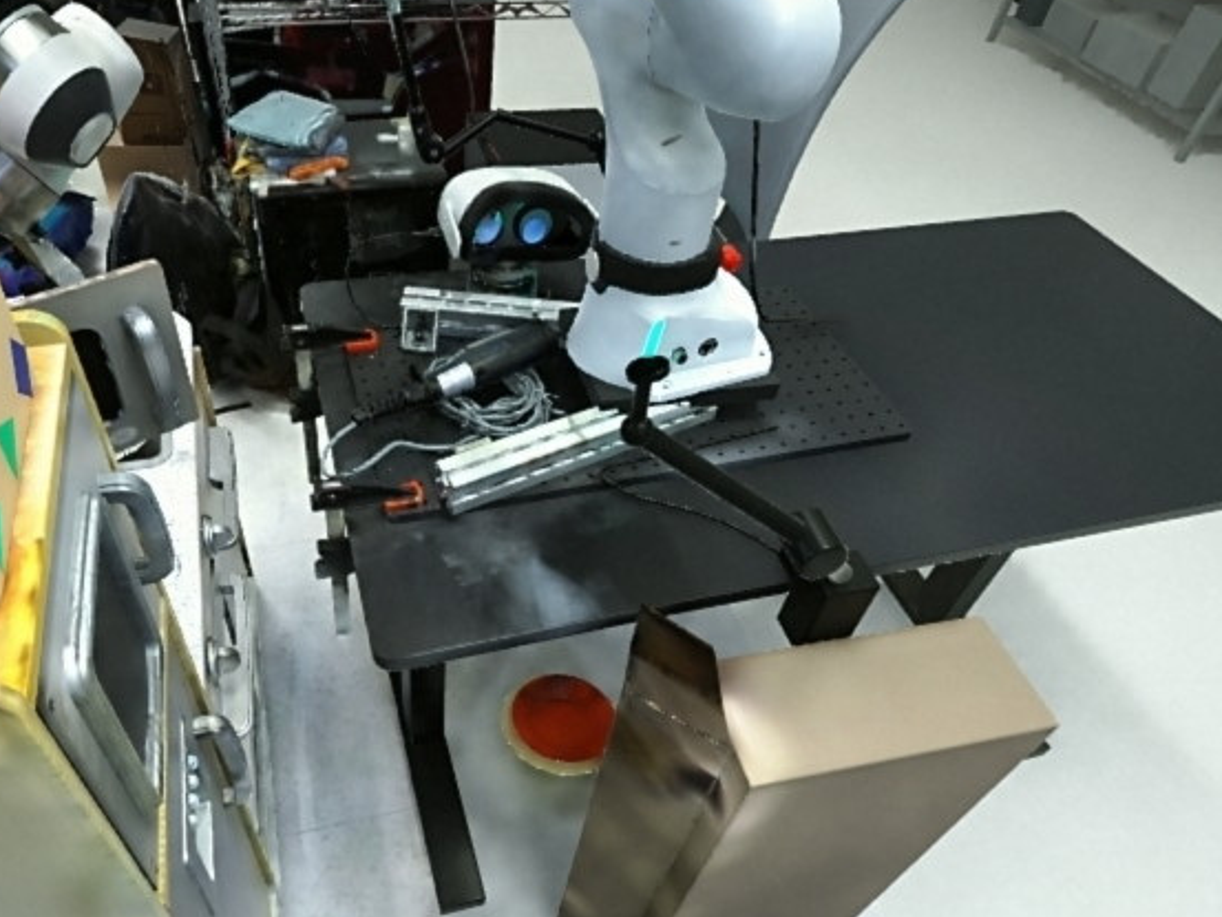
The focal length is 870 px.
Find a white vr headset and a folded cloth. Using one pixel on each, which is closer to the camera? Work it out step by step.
White vr headset: pixel (560, 217), depth ≈ 110.5 cm
Folded cloth: pixel (317, 146), depth ≈ 178.3 cm
Compare the depths: 110.5 < 178.3
Answer: white vr headset
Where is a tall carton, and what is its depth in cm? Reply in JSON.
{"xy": [818, 814], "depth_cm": 80.5}
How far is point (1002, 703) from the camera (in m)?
0.785
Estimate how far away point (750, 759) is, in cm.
73.4
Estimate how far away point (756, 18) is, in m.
0.634
